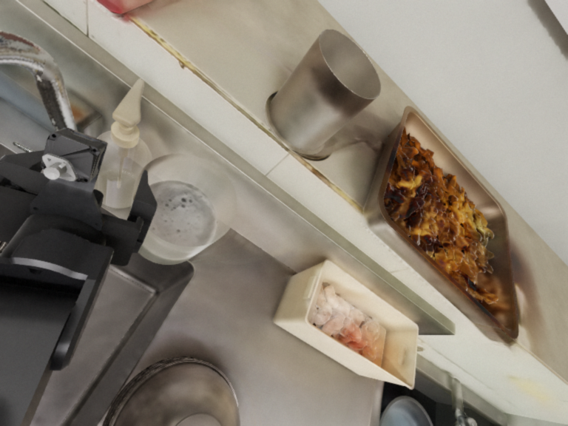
Compared with the steel canister near 310,100, is the spot at 265,180 closer to the camera?
(1) No
(2) Yes
1
For this image, is the camera closer to the cream plastic tray near 297,301 or not, when compared with the spot at 31,325?
(1) No
(2) Yes
1
Report the depth value at the spot at 200,23.
(1) 11 inches
(2) 15 inches
(3) 7 inches
(4) 21 inches
2
